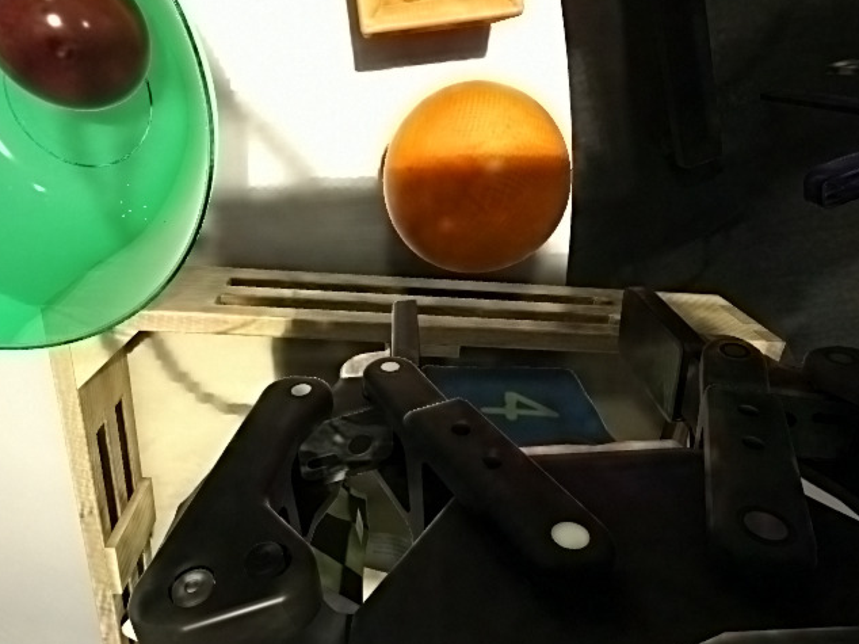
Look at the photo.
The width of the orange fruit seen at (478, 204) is 6.7cm.
